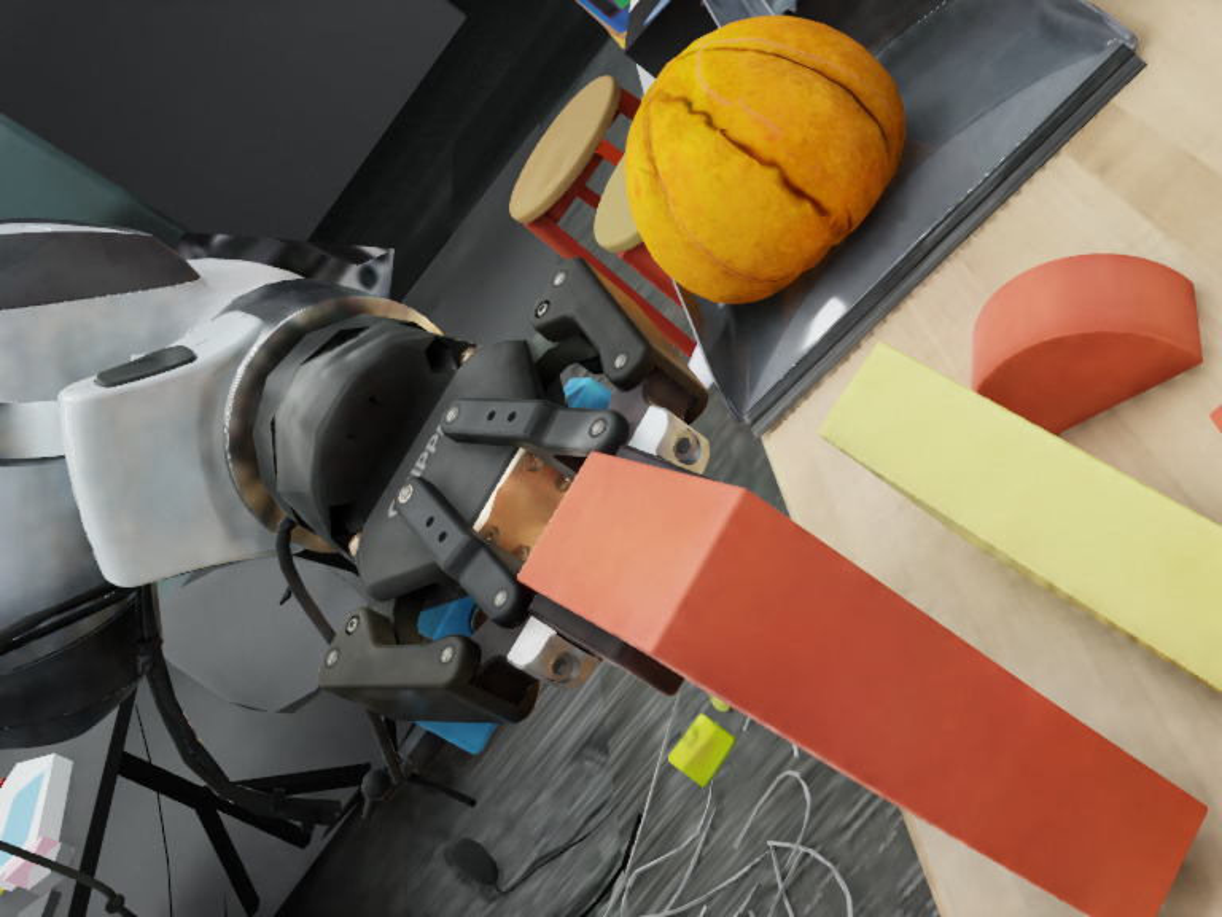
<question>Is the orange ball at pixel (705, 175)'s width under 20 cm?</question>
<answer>yes</answer>
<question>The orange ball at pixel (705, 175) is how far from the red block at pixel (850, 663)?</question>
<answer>approx. 35.2 cm</answer>
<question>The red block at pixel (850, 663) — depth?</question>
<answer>approx. 25.8 cm</answer>
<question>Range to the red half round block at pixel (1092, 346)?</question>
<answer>approx. 40.7 cm</answer>
